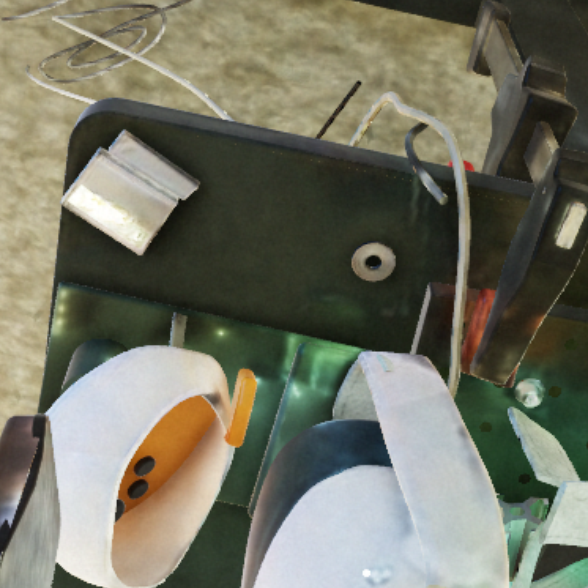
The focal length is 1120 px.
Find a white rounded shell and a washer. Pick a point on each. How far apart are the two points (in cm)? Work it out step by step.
White rounded shell: at (117, 522), depth ≈ 45.8 cm
Washer: at (385, 264), depth ≈ 48.9 cm
Difference in the image plane ≈ 15.4 cm
Depth difference = 48.9 - 45.8 = 3.1 cm
Distance = √(difference in the image plane² + depth difference²) = √(15.4² + 3.1²) = 15.7 cm
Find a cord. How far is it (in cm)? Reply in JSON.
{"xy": [357, 139], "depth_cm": 58.9}
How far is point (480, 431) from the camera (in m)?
0.52
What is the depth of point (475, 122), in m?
1.23
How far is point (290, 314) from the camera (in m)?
0.51
